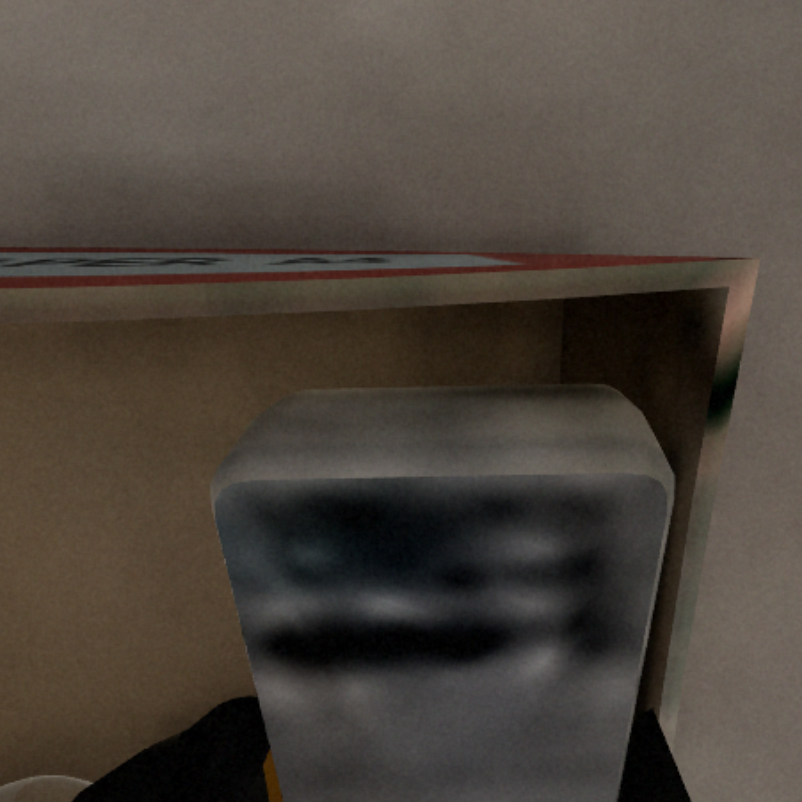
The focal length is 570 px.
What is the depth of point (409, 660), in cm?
6.7
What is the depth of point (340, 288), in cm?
6.8
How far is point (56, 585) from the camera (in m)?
0.148
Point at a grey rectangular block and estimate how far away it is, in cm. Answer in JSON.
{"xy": [406, 724], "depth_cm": 7.1}
